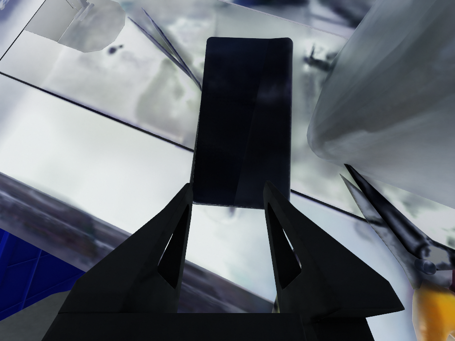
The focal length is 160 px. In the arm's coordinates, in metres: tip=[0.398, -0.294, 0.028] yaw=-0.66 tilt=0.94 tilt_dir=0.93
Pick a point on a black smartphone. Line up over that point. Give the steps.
Black smartphone: pixel (239, 120)
Going straight down, the gripper lands at: (228, 189)
Error right in the picture ≈ 0.011 m
Error up in the picture ≈ 0.063 m
Picture right, in the arm's axes = (cos(yaw), sin(yaw)) = (cos(-0.66), sin(-0.66)) = (0.790, -0.613)
Picture up, in the arm's axes = (-sin(yaw), cos(yaw)) = (0.613, 0.790)
Move = error right × picture right + error up × picture up = 0.011 × (0.790, -0.613) + 0.063 × (0.613, 0.790) = (0.047, 0.043) m
Target = tip + move = (0.398, -0.294) + (0.047, 0.043) = (0.445, -0.251) m
Length of the move = √(0.047² + 0.043²) = 0.064 m
Lined up already (within 0.02 m)? 0.064 ≥ 0.02, so no
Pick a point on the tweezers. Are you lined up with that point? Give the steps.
Tweezers: pixel (185, 68)
Going straight down, the gripper lands at: (228, 189)
Error right in the picture ≈ -0.044 m
Error up in the picture ≈ 0.123 m
Picture right, in the arm's axes = (cos(yaw), sin(yaw)) = (cos(-0.66), sin(-0.66)) = (0.790, -0.613)
Picture up, in the arm's axes = (-sin(yaw), cos(yaw)) = (0.613, 0.790)
Move = error right × picture right + error up × picture up = -0.044 × (0.790, -0.613) + 0.123 × (0.613, 0.790) = (0.041, 0.124) m
Target = tip + move = (0.398, -0.294) + (0.041, 0.124) = (0.439, -0.170) m
Length of the move = √(0.041² + 0.124²) = 0.131 m
Lined up (within 0.02 m)? 0.131 ≥ 0.02, so no
